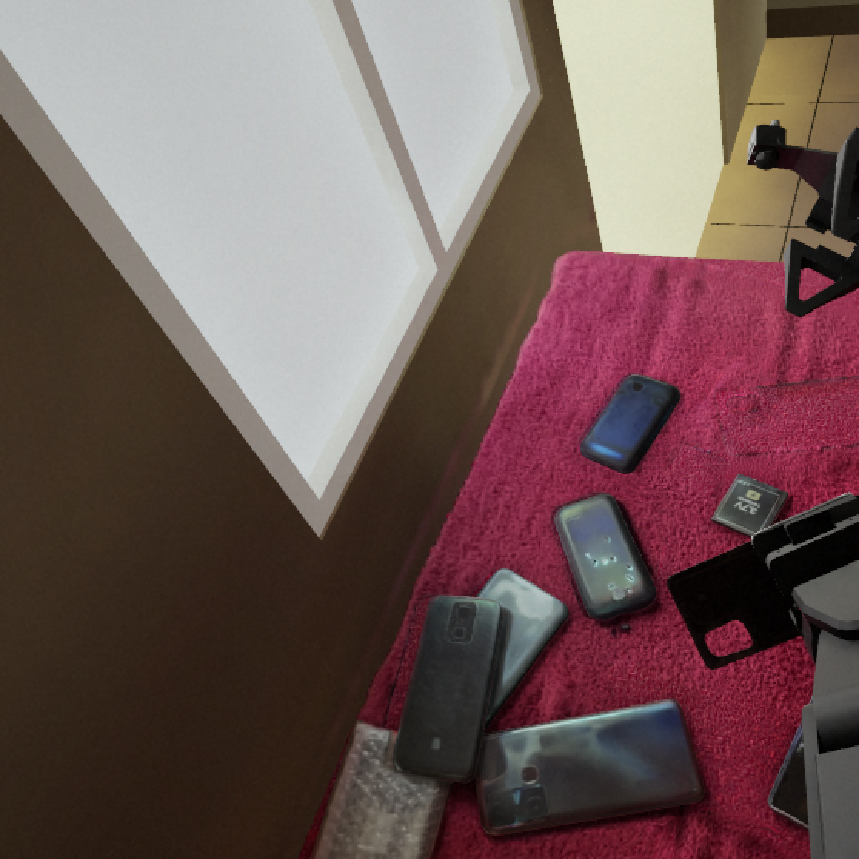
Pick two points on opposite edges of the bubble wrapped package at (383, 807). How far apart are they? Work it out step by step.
Real span ≈ 9.4 cm
Edges: (331, 791), (440, 826)
Span in pixels = √((440 - 331)² + (826 - 791)²) = 114 px
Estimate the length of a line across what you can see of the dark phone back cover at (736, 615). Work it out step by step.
Real span ≈ 7.4 cm
Edges: (711, 557), (753, 653)
Span in pixels = √((753 - 711)² + (653 - 557)²) = 105 px
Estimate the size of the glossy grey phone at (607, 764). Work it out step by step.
Real span ≈ 16.9 cm
Edges: (476, 789), (694, 748)
Span in pixels = √((694 - 476)² + (789 - 748)²) = 222 px
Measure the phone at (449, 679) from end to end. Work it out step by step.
Real span ≈ 15.4 cm
Edges: (431, 778), (465, 595)
Span in pixels = √((465 - 431)² + (778 - 595)²) = 186 px
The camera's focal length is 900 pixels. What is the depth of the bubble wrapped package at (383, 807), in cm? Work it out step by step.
Depth = focal length · real span / span in pixels = 900 · 9.4 / 114 = 74.2 cm
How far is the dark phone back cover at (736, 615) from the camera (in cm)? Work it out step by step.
Depth = focal length · real span / span in pixels = 900 · 7.4 / 105 = 63.4 cm
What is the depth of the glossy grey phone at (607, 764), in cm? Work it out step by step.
Depth = focal length · real span / span in pixels = 900 · 16.9 / 222 = 68.5 cm
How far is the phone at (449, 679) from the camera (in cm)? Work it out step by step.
Depth = focal length · real span / span in pixels = 900 · 15.4 / 186 = 74.5 cm
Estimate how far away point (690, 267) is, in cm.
100.0
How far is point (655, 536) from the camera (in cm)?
80.4
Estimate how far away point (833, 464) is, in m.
0.798
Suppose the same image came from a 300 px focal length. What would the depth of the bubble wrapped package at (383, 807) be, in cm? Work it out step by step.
Depth = focal length · real span / span in pixels = 300 · 9.4 / 114 = 24.7 cm
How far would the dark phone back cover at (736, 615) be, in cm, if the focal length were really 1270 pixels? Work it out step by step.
Depth = focal length · real span / span in pixels = 1270 · 7.4 / 105 = 89.5 cm
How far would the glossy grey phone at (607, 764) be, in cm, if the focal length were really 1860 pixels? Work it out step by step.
Depth = focal length · real span / span in pixels = 1860 · 16.9 / 222 = 141.6 cm
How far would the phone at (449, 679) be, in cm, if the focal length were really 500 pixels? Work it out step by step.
Depth = focal length · real span / span in pixels = 500 · 15.4 / 186 = 41.4 cm
